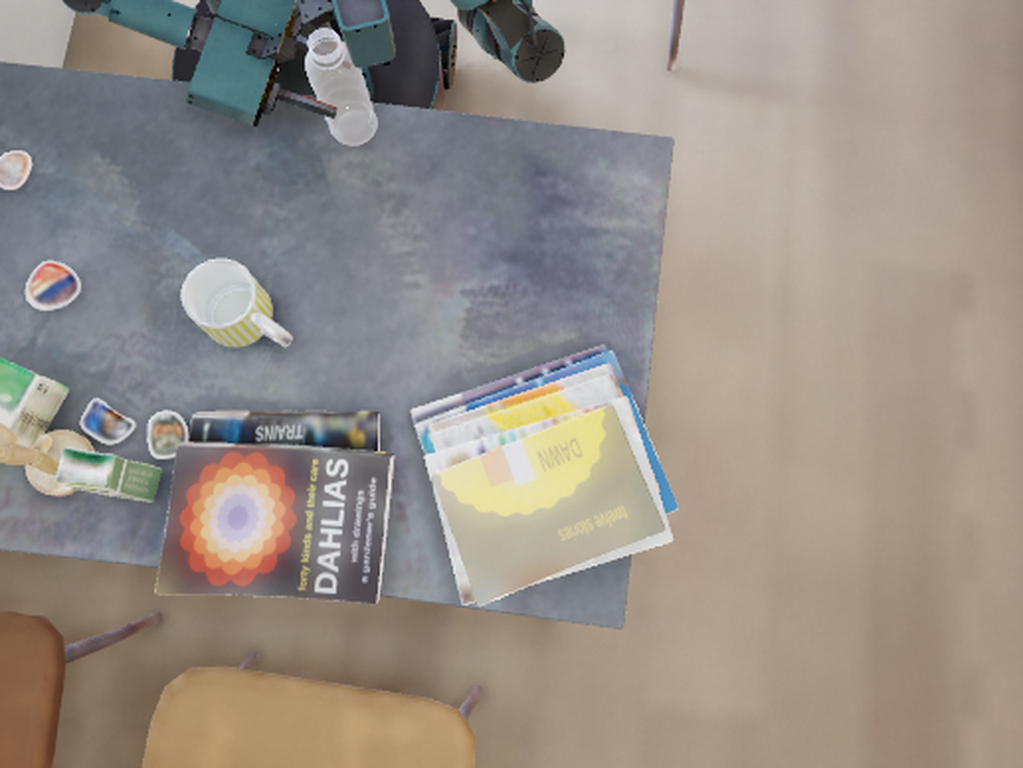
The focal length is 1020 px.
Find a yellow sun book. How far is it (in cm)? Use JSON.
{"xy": [574, 519], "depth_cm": 103.8}
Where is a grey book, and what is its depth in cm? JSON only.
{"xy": [464, 396], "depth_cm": 115.8}
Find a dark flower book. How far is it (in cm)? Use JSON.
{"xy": [256, 503], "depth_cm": 109.2}
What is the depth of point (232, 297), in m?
1.20
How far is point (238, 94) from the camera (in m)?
1.11
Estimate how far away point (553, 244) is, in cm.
124.1
